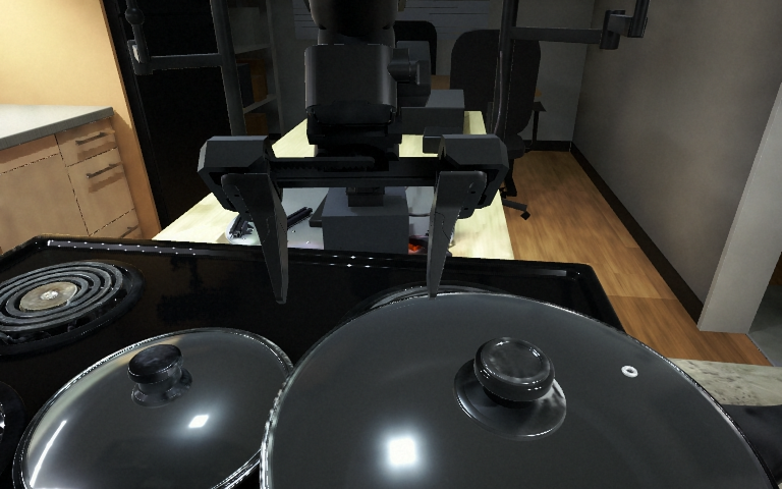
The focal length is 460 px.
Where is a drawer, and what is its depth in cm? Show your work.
Location: (107, 189)
Endpoints: (91, 157), (112, 220)
Span in the image = √((112 − 91)² + (220 − 157)²) = 66 px
True span ≈ 27.3 cm
Depth = focal length × true span / span in the image = 460 × 27.3 / 66 = 190.3 cm
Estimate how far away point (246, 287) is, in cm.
54.5
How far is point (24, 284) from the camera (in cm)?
53.2
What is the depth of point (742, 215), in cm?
168.7
